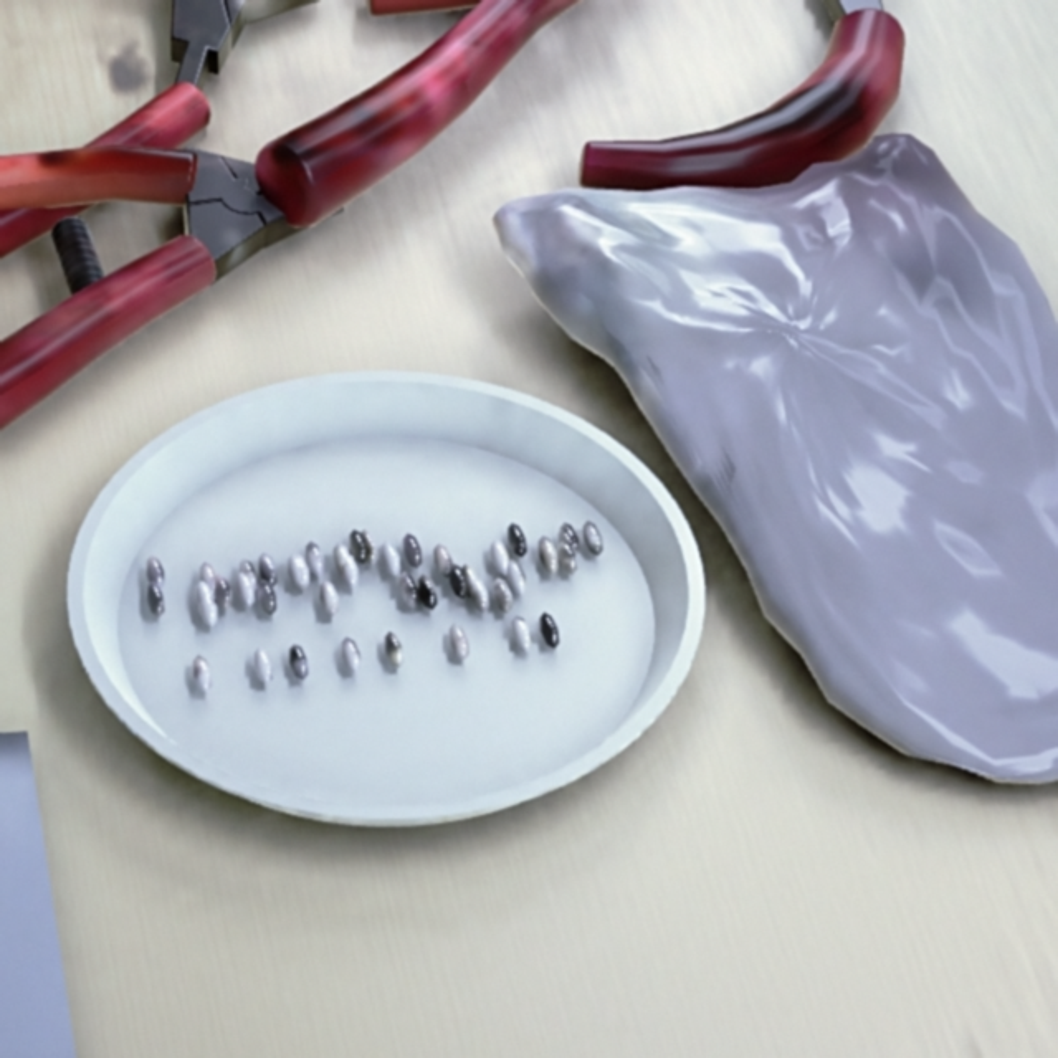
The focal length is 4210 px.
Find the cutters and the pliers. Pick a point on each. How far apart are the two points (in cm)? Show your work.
Cutters: at (457, 65), depth ~ 89.2 cm
Pliers: at (50, 349), depth ~ 83.6 cm
Difference in the image plane ~ 10.2 cm
Depth difference = 89.2 - 83.6 = 5.6 cm
Straight-line distance = sqrt(difference in the image plane**2 + depth difference**2) = sqrt(10.2**2 + 5.6**2) = 11.6 cm
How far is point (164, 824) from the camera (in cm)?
76.2
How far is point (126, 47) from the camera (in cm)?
92.8
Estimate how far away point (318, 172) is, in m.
0.86
